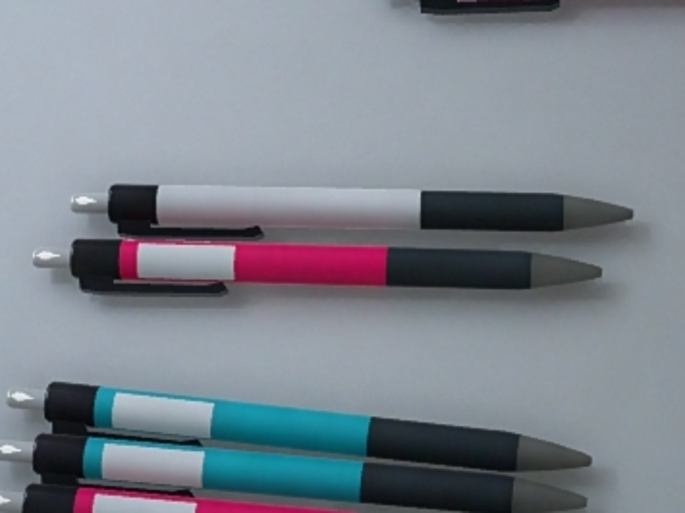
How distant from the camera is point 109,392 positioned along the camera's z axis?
542 mm

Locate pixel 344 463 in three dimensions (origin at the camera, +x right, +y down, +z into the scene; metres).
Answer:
(0.000, 0.049, 0.529)

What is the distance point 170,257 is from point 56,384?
0.043 metres

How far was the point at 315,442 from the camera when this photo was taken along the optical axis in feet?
1.752

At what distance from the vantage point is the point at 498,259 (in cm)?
55.2

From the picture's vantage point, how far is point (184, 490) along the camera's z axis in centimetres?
53.3

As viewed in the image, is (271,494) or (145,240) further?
(145,240)

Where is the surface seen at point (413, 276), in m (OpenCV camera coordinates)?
(0.018, 0.005, 0.554)

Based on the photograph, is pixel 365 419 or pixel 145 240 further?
pixel 145 240

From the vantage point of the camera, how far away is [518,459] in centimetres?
52.8

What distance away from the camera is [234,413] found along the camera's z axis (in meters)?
0.537

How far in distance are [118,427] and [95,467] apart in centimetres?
1.3

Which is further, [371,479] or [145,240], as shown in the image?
[145,240]

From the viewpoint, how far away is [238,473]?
53.0cm

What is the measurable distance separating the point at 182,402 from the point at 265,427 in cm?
2.1

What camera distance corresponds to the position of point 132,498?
0.528m
